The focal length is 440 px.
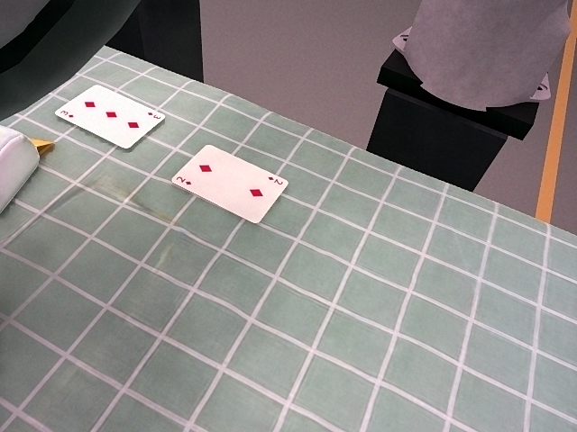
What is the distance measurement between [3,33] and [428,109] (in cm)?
49.1

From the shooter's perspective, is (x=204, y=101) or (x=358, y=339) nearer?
(x=358, y=339)

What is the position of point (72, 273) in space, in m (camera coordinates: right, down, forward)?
(-0.155, 0.041, 0.313)

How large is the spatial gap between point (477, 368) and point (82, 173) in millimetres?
346

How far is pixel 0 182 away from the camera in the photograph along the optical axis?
327 mm

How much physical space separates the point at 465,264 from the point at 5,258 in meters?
0.35

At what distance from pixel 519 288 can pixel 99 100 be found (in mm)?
412

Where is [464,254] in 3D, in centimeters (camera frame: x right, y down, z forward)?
(14.5, 3.1, 35.8)

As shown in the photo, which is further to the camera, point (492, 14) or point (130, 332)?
point (492, 14)

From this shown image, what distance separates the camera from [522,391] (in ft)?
0.96

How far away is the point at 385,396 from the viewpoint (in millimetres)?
280

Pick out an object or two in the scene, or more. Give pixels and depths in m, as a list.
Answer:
- playing card [247, 184]: 0.378 m

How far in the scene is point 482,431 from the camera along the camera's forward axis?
27.5 centimetres

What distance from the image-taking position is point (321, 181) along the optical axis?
1.296 feet

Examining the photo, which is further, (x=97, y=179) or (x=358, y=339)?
(x=97, y=179)

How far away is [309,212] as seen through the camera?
0.37m

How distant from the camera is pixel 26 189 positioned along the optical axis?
0.36m

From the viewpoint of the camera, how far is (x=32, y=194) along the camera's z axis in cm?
35.4
